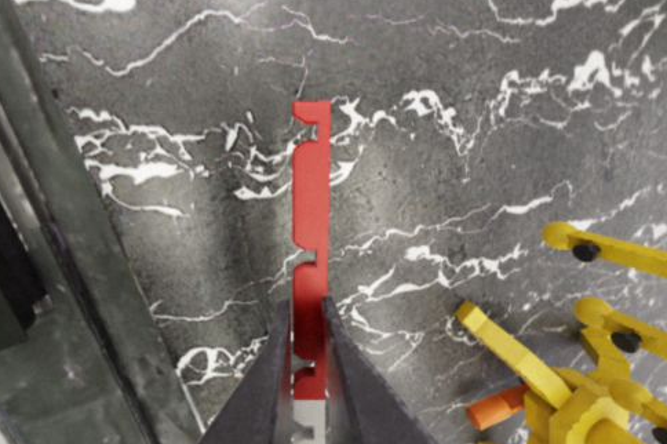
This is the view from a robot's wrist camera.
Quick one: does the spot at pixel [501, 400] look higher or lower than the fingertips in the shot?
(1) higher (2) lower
2
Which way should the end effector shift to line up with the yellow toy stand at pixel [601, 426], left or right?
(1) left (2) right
2
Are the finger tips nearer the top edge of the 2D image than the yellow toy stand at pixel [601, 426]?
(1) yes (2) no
1
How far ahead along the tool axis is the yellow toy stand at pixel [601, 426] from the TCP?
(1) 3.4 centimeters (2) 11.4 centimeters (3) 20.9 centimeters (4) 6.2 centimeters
1
